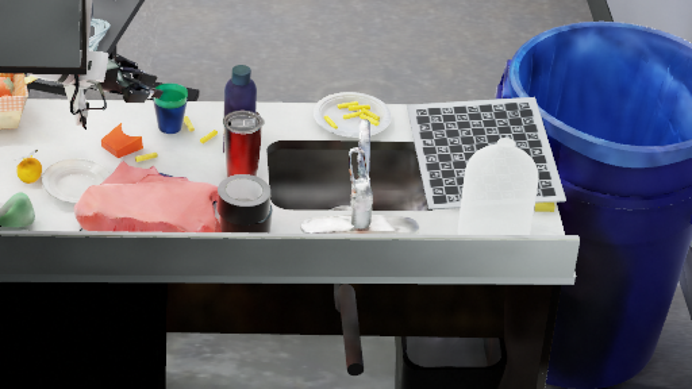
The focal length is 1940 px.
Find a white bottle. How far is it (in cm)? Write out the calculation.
Pixel: (496, 192)
Edges: (463, 183), (536, 192)
Apparent size = √((536 − 463)² + (192 − 183)²) = 74 px
Real size ≈ 15.4 cm
Distance from the camera = focal length × real size ÷ apparent size = 1940 × 15.4 ÷ 74 = 403.7 cm
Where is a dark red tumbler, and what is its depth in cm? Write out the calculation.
Pixel: (238, 143)
Edges: (224, 151), (259, 151)
Apparent size = 259 − 224 = 35 px
Real size ≈ 7.7 cm
Distance from the camera = focal length × real size ÷ apparent size = 1940 × 7.7 ÷ 35 = 426.8 cm
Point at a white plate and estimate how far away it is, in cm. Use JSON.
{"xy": [345, 127], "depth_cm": 453.1}
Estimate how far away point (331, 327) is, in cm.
466.8
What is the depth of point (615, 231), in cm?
478.1
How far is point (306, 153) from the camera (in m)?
4.511
